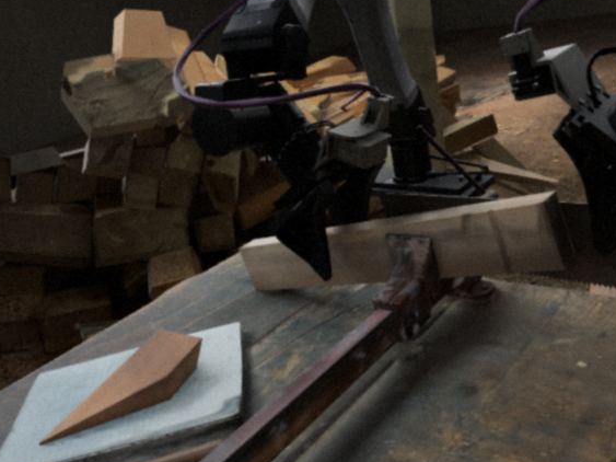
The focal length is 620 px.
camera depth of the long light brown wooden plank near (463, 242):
0.572 metres.
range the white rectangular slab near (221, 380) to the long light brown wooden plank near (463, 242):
0.275 metres.
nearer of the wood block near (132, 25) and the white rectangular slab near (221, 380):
The white rectangular slab.
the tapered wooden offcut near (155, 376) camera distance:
0.616 metres.
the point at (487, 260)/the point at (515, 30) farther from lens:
The point at (487, 260).
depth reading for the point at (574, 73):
0.472 metres.
